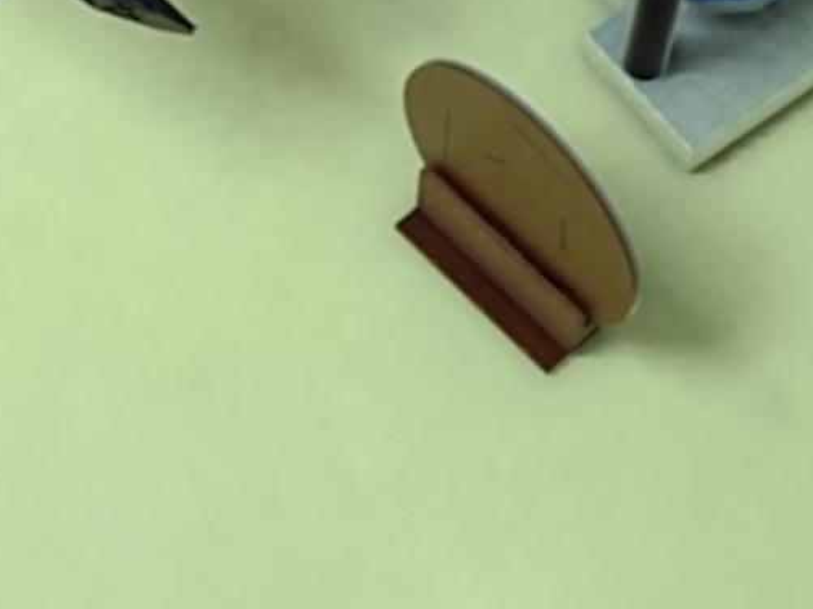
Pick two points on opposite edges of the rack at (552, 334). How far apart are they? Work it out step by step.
Physical size ≈ 10.6 cm
Edges: (416, 204), (574, 351)
Size in the image = sqrt((574 - 416)^2 + (351 - 204)^2) = 216 px
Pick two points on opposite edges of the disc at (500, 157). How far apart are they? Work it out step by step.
Physical size ≈ 14.4 cm
Edges: (411, 70), (640, 294)
Size in the image = sqrt((640 - 411)^2 + (294 - 70)^2) = 320 px
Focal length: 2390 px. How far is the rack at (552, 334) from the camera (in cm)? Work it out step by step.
Depth = focal length * physical size / size in the image = 2390 * 10.6 / 216 = 117.3 cm
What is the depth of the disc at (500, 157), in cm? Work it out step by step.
Depth = focal length * physical size / size in the image = 2390 * 14.4 / 320 = 107.5 cm
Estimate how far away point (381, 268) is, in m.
1.13
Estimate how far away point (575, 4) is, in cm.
121.3
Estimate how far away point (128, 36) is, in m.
1.18
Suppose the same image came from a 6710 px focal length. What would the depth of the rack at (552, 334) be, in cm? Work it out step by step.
Depth = focal length * physical size / size in the image = 6710 * 10.6 / 216 = 329.3 cm
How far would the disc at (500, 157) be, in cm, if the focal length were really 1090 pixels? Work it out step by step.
Depth = focal length * physical size / size in the image = 1090 * 14.4 / 320 = 49.0 cm
